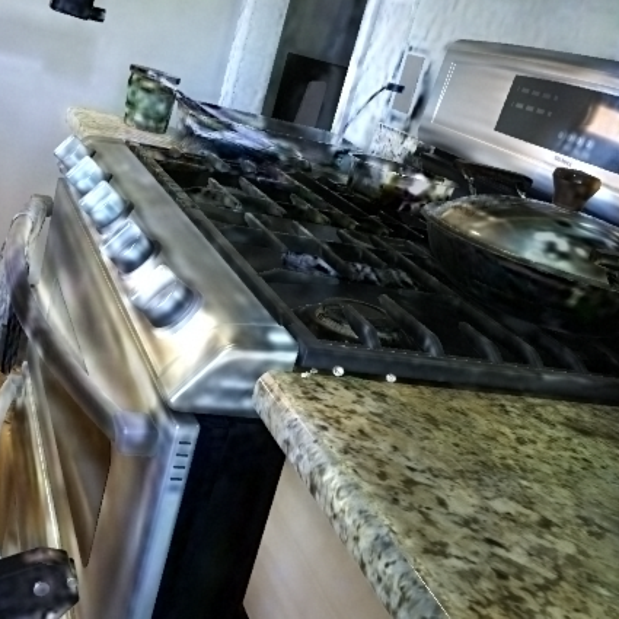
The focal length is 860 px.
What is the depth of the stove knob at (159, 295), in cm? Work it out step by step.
Physical size ≈ 4.0 cm
Opposite edges: (144, 279), (180, 316)
Size in pixels = √((180 − 144)² + (316 − 279)²) = 52 px
Depth = focal length × physical size ÷ size in pixels = 860 × 4.0 ÷ 52 = 66.2 cm
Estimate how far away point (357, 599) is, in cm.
48.1
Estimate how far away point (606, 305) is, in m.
0.751
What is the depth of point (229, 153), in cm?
141.4
